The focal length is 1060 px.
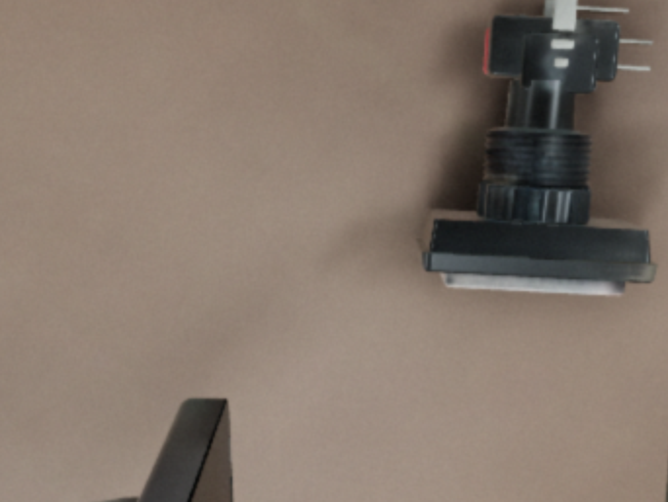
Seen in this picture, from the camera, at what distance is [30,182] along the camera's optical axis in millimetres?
264

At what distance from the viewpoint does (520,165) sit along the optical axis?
9.15 inches

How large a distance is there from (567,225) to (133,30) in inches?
4.37

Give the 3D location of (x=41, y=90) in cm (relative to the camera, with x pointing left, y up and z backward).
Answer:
(6.9, 3.8, -25.8)

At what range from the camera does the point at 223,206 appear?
26.3cm

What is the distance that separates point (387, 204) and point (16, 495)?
126mm

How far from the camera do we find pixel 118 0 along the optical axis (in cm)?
25.3

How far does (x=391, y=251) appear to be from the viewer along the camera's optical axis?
0.868ft

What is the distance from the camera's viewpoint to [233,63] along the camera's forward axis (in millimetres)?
255

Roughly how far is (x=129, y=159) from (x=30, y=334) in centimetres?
5.3

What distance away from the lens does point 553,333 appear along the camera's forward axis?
0.879 feet

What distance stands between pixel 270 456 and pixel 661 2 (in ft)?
0.492

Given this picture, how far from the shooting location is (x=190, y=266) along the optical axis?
10.53 inches

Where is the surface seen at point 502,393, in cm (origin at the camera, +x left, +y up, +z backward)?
(-4.4, -3.7, -27.3)

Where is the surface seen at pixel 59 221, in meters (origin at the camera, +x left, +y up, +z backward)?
(0.067, 0.007, -0.266)

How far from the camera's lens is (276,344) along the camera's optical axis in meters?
0.272
